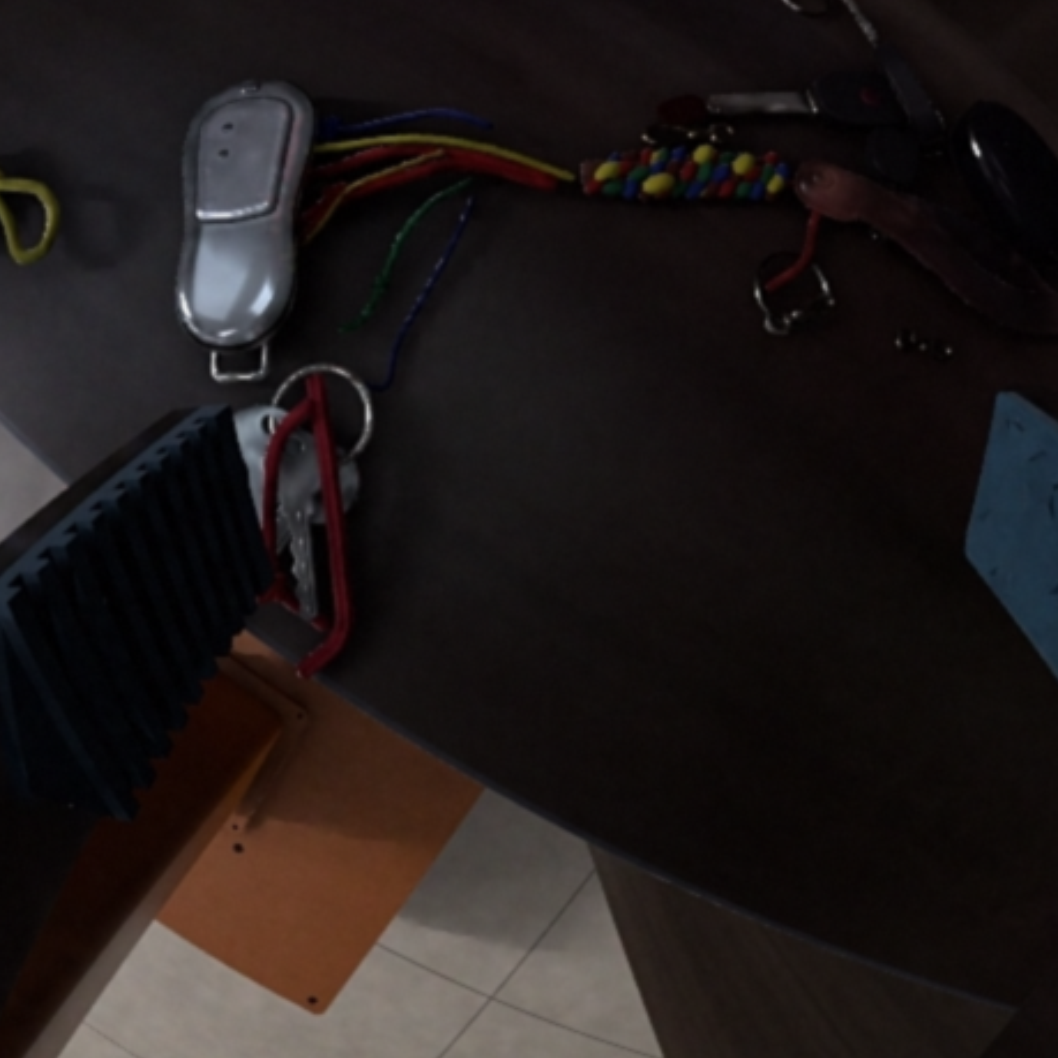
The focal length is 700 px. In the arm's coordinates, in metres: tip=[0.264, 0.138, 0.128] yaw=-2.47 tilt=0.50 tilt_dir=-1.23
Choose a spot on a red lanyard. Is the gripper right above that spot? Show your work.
Red lanyard: at (337, 538)
Going straight down, the gripper lands at: (533, 494)
Gap right in the picture ~ -0.054 m
Gap up in the picture ~ -0.010 m
Picture right, in the arm's axes = (cos(yaw), sin(yaw)) = (cos(-2.47), sin(-2.47)) = (-0.783, -0.622)
Picture up, in the arm's axes = (-sin(yaw), cos(yaw)) = (0.622, -0.783)
Move = gap right * picture right + gap up * picture up = -0.054 * (-0.783, -0.622) + (-0.010) * (0.622, -0.783) = (0.036, 0.041) m
New position = tip + move = (0.264, 0.138) + (0.036, 0.041) = (0.300, 0.179) m
Length of the move = sqrt(0.036**2 + 0.041**2) = 0.055 m
Lined up (within 0.02 m)? 0.055 >= 0.02, so no
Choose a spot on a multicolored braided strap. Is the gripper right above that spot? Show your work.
Multicolored braided strap: at (316, 222)
Going straight down, the gripper lands at: (533, 494)
Gap right in the picture ~ -0.063 m
Gap up in the picture ~ 0.082 m
Picture right, in the arm's axes = (cos(yaw), sin(yaw)) = (cos(-2.47), sin(-2.47)) = (-0.783, -0.622)
Picture up, in the arm's axes = (-sin(yaw), cos(yaw)) = (0.622, -0.783)
Move = gap right * picture right + gap up * picture up = -0.063 * (-0.783, -0.622) + 0.082 * (0.622, -0.783) = (0.100, -0.025) m
New position = tip + move = (0.264, 0.138) + (0.100, -0.025) = (0.364, 0.113) m
Length of the move = sqrt(0.100**2 + (-0.025)**2) = 0.103 m
Lined up (within 0.02 m)? 0.103 >= 0.02, so no
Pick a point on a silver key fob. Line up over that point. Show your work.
Silver key fob: at (238, 305)
Going straight down, the gripper lands at: (533, 494)
Gap right in the picture ~ -0.082 m
Gap up in the picture ~ 0.053 m
Picture right, in the arm's axes = (cos(yaw), sin(yaw)) = (cos(-2.47), sin(-2.47)) = (-0.783, -0.622)
Picture up, in the arm's axes = (-sin(yaw), cos(yaw)) = (0.622, -0.783)
Move = gap right * picture right + gap up * picture up = -0.082 * (-0.783, -0.622) + 0.053 * (0.622, -0.783) = (0.097, 0.010) m
New position = tip + move = (0.264, 0.138) + (0.097, 0.010) = (0.361, 0.148) m
Length of the move = sqrt(0.097**2 + 0.010**2) = 0.098 m
Lined up to begin with (within 0.02 m)? 0.098 >= 0.02, so no
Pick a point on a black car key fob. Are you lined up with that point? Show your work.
Black car key fob: at (994, 169)
Going straight down, the gripper lands at: (533, 494)
Gap right in the picture ~ 0.165 m
Gap up in the picture ~ 0.114 m
Picture right, in the arm's axes = (cos(yaw), sin(yaw)) = (cos(-2.47), sin(-2.47)) = (-0.783, -0.622)
Picture up, in the arm's axes = (-sin(yaw), cos(yaw)) = (0.622, -0.783)
Move = gap right * picture right + gap up * picture up = 0.165 * (-0.783, -0.622) + 0.114 * (0.622, -0.783) = (-0.058, -0.192) m
New position = tip + move = (0.264, 0.138) + (-0.058, -0.192) = (0.206, -0.054) m
Length of the move = sqrt((-0.058)**2 + (-0.192)**2) = 0.201 m
Lined up (within 0.02 m)? 0.201 >= 0.02, so no
